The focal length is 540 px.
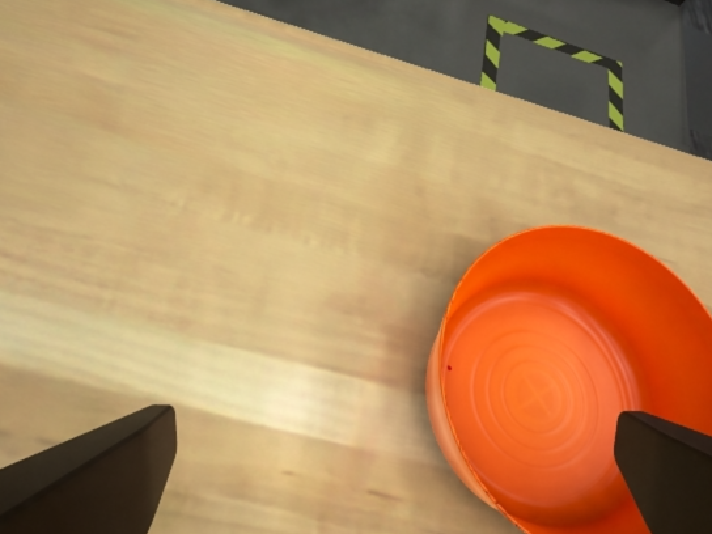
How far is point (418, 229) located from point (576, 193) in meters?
0.092

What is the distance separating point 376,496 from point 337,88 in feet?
0.624

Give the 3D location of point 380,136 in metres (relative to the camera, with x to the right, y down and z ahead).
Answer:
(0.012, -0.064, 0.265)

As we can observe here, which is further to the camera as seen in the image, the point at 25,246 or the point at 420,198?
the point at 420,198

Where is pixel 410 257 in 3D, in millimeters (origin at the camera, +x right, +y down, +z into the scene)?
(25, -4, 244)

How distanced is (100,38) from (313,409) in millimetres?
198

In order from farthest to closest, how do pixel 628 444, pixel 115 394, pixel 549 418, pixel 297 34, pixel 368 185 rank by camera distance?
pixel 297 34
pixel 368 185
pixel 549 418
pixel 115 394
pixel 628 444

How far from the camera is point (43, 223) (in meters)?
0.216

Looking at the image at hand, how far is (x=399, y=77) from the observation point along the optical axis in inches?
11.08

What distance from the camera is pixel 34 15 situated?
25.0 centimetres

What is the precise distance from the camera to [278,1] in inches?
62.08

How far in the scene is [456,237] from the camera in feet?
0.828

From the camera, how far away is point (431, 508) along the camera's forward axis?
0.674ft

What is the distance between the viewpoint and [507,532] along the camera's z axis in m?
0.208

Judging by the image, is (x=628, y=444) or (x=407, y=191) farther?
(x=407, y=191)

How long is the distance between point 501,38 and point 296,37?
165.5 cm

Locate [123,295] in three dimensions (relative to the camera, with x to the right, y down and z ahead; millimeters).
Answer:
(-91, 11, 212)

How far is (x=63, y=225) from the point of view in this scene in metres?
0.217

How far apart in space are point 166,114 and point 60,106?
0.044m

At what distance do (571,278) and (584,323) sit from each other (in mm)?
26

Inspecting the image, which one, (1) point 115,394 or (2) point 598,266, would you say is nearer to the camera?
(1) point 115,394

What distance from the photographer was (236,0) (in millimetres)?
1544

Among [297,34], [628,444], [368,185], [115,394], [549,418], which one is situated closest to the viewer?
[628,444]
